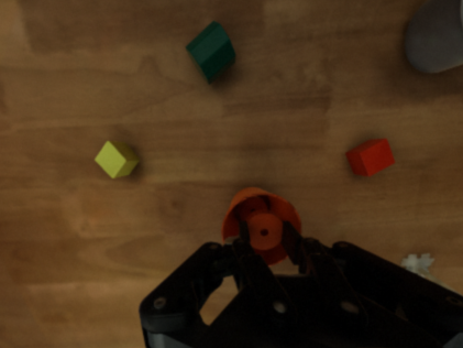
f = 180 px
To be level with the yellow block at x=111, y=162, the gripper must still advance 5.4 cm.
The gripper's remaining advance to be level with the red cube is 6.0 cm.
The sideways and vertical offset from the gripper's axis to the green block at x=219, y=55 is 4.2 cm left and 16.2 cm up.
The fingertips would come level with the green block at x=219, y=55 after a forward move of 5.7 cm.
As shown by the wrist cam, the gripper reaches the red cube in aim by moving up.
